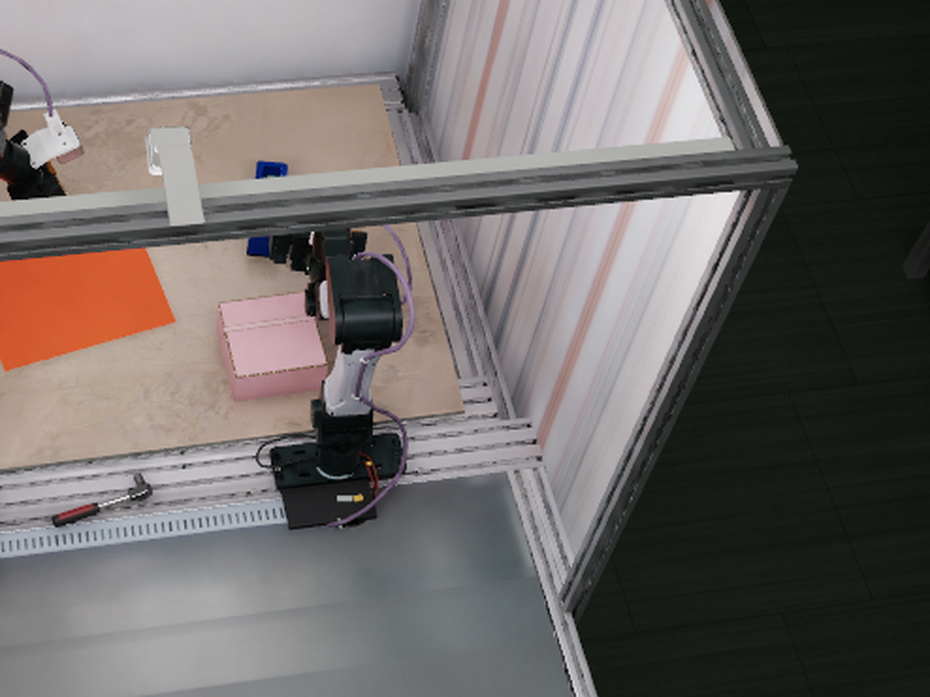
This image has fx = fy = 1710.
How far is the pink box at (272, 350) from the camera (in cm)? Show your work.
True size ≈ 15.8 cm
Opposite edges: (264, 295), (279, 395)
Size in the image = √((279 - 264)² + (395 - 295)²) = 101 px
Depth = focal length × true size / size in the image = 1710 × 15.8 / 101 = 267.5 cm
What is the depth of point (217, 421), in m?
2.608
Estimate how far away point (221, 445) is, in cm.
259.7
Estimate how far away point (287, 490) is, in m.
2.539
